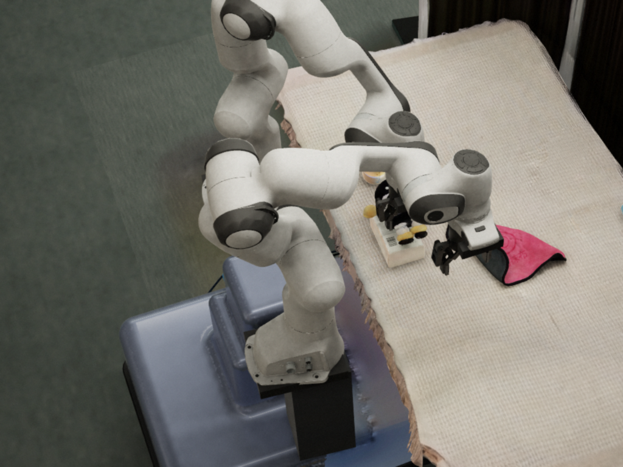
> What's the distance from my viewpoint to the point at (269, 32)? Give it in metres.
2.93
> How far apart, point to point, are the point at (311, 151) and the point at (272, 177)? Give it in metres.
0.10
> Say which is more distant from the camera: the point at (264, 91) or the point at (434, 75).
point at (434, 75)
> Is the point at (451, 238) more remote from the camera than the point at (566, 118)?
No.
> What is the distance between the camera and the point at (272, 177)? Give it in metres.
2.58
